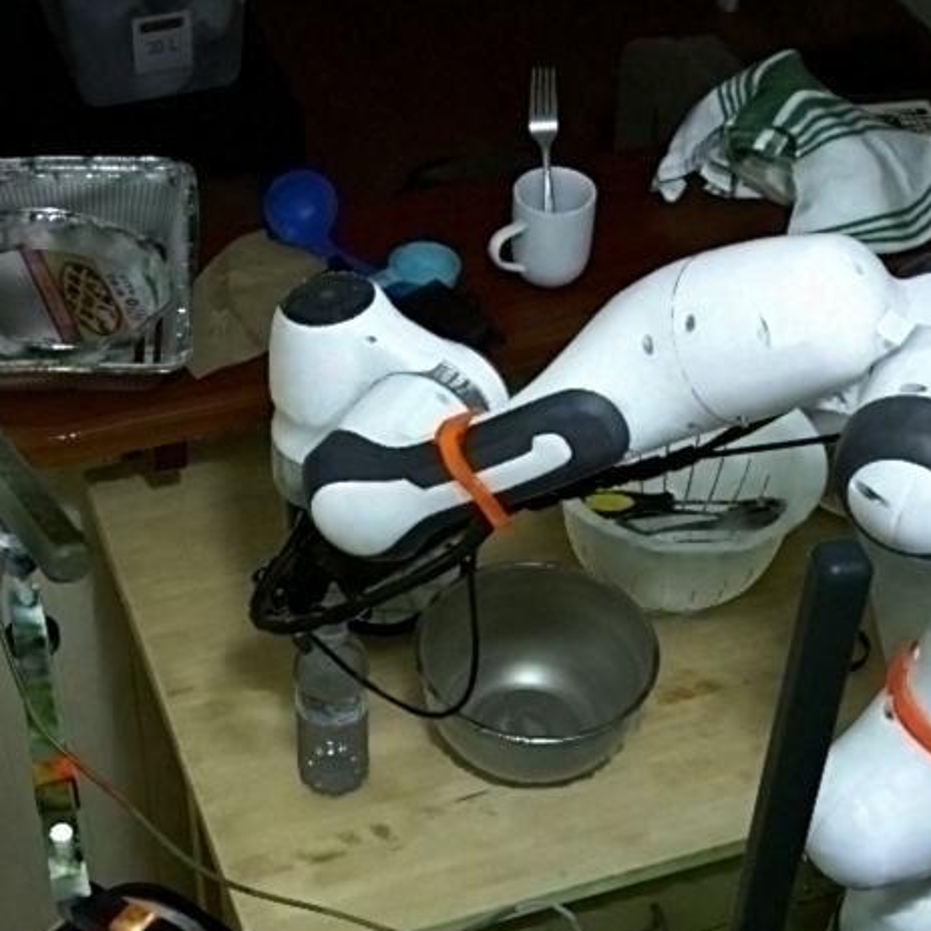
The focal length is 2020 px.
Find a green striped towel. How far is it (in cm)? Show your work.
Pixel: (871, 204)
Edge pixels: (697, 104), (921, 243)
Span in the image = √((921 - 697)² + (243 - 104)²) = 264 px
True span ≈ 27.2 cm
Depth = focal length × true span / span in the image = 2020 × 27.2 / 264 = 208.1 cm
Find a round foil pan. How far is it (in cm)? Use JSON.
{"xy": [109, 296], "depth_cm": 203.0}
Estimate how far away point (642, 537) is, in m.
1.80
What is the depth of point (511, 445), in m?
1.28
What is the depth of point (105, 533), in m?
2.04
